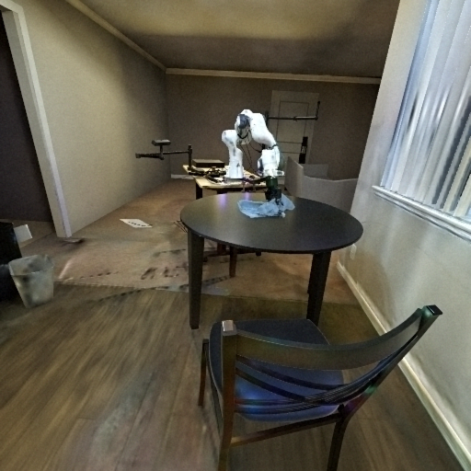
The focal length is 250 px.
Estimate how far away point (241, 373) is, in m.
0.481
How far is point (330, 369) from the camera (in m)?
0.445
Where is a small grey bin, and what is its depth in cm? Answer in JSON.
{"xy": [33, 280], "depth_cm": 164.8}
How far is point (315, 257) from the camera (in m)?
1.198
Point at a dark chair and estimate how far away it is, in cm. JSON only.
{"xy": [258, 358], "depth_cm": 44.6}
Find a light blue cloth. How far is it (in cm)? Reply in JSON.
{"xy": [269, 208], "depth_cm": 149.4}
